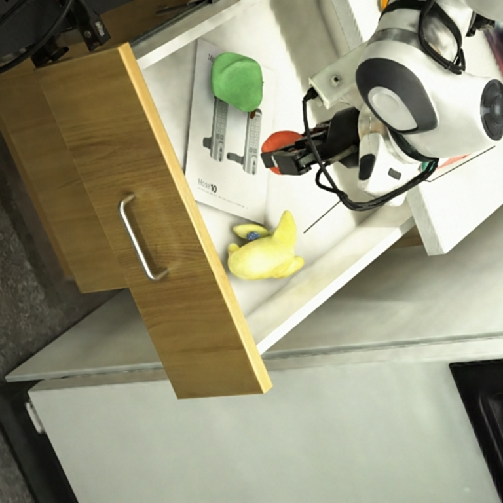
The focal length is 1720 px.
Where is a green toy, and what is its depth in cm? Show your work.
Position in the image: (232, 70)
Edges: (211, 68), (262, 94)
Apparent size = sqrt((262 - 211)^2 + (94 - 68)^2) = 57 px
Real size ≈ 7.4 cm
Depth = focal length * real size / apparent size = 1720 * 7.4 / 57 = 223.3 cm
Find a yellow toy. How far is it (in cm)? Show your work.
Position in the image: (269, 259)
Edges: (255, 224), (271, 277)
Apparent size = sqrt((271 - 255)^2 + (277 - 224)^2) = 55 px
Real size ≈ 7.2 cm
Depth = focal length * real size / apparent size = 1720 * 7.2 / 55 = 225.2 cm
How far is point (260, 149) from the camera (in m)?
2.29
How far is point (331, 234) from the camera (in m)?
2.40
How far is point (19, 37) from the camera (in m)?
1.97
